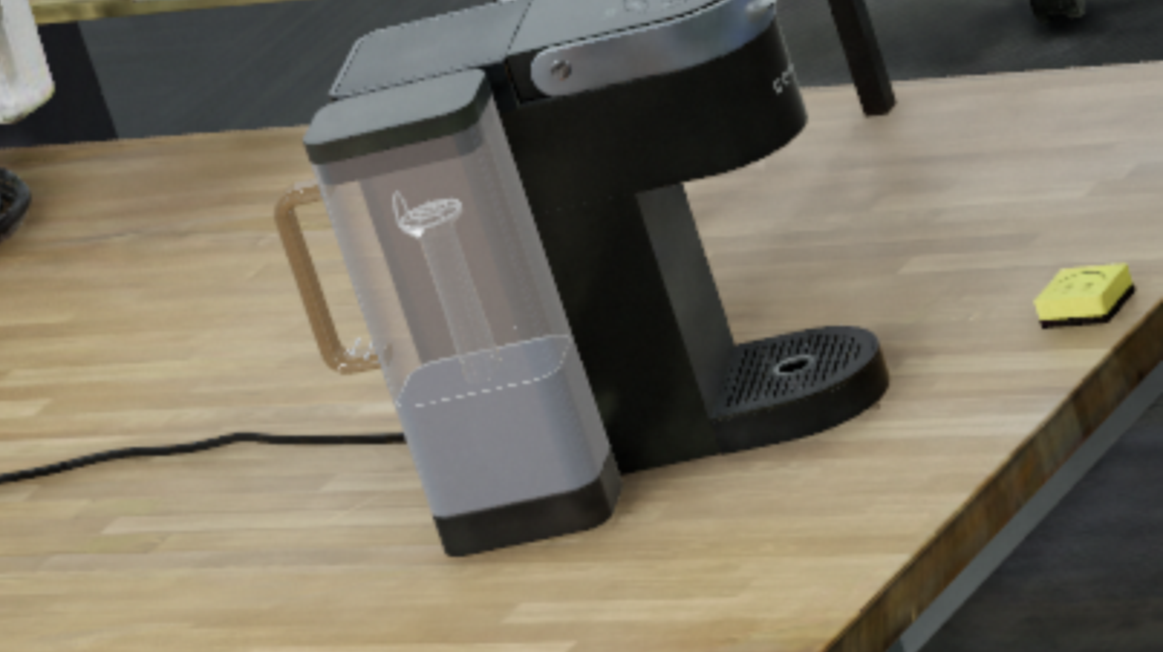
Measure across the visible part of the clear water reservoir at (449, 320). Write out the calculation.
Actual size ≈ 16.3 cm
Endpoints: (325, 363), (556, 285)
Size in pixels = √((556 - 325)² + (363 - 285)²) = 244 px
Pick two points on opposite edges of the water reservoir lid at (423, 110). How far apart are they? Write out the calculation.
Actual size ≈ 12.5 cm
Endpoints: (303, 138), (490, 95)
Size in pixels = √((490 - 303)² + (138 - 95)²) = 192 px
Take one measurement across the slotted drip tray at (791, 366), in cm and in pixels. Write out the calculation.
Actual size ≈ 10.2 cm
Endpoints: (730, 380), (873, 348)
Size in pixels = √((873 - 730)² + (380 - 348)²) = 147 px
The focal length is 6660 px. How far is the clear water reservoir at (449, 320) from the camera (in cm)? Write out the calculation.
Distance = focal length · actual size / size in pixels = 6660 · 16.3 / 244 = 444.9 cm
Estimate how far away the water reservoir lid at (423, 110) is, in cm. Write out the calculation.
Distance = focal length · actual size / size in pixels = 6660 · 12.5 / 192 = 433.6 cm
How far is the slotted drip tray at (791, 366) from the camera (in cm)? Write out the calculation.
Distance = focal length · actual size / size in pixels = 6660 · 10.2 / 147 = 462.1 cm
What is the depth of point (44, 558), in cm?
466.9
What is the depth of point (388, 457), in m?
4.637
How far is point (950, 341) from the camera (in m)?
4.501
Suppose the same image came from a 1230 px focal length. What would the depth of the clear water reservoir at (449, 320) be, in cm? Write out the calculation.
Distance = focal length · actual size / size in pixels = 1230 · 16.3 / 244 = 82.2 cm
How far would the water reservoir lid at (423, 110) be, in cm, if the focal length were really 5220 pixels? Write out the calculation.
Distance = focal length · actual size / size in pixels = 5220 · 12.5 / 192 = 339.8 cm
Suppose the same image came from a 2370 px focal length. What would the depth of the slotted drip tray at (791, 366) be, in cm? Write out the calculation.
Distance = focal length · actual size / size in pixels = 2370 · 10.2 / 147 = 164.4 cm
